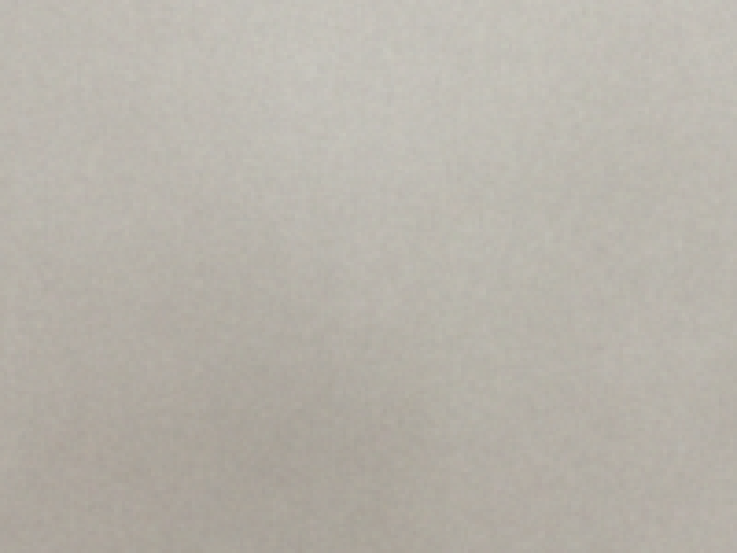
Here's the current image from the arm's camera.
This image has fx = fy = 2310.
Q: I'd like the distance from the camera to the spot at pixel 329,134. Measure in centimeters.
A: 24.1 cm from the camera.
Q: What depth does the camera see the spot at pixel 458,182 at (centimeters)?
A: It's 24.2 cm away.
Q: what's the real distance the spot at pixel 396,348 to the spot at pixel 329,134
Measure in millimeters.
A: ~28 mm
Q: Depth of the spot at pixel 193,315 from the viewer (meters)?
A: The spot at pixel 193,315 sits about 0.257 m away.
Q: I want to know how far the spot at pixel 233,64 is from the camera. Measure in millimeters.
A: It's roughly 238 mm from the lens.
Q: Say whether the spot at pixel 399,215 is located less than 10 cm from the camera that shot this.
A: Nope
